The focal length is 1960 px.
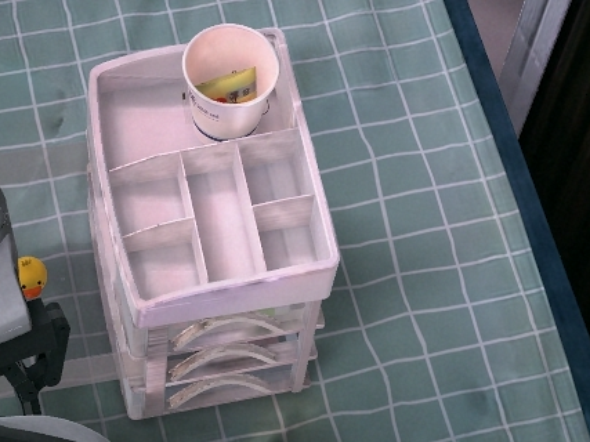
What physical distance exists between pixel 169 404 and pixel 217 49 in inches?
12.48

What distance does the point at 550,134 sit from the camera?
204.1 cm

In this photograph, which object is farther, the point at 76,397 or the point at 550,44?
the point at 550,44

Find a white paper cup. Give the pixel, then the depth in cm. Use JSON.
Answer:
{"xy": [225, 43], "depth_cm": 153.3}

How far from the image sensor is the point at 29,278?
1.599 m

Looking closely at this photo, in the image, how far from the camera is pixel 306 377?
1.679m

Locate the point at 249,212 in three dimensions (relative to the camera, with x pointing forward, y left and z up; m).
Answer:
(1.508, 0.035, 0.007)

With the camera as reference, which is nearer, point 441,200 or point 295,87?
point 295,87

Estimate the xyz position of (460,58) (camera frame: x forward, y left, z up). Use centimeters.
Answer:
(184.4, -15.6, 15.3)

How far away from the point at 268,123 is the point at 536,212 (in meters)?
0.323

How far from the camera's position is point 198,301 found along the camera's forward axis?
147.0 cm

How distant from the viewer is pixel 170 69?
5.165 feet

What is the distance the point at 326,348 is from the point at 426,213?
0.541 ft

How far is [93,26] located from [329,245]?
46.3 centimetres

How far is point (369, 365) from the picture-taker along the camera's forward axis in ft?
5.568

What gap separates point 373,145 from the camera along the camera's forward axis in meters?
1.801

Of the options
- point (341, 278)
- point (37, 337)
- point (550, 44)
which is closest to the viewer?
point (37, 337)

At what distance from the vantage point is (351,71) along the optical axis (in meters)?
1.834
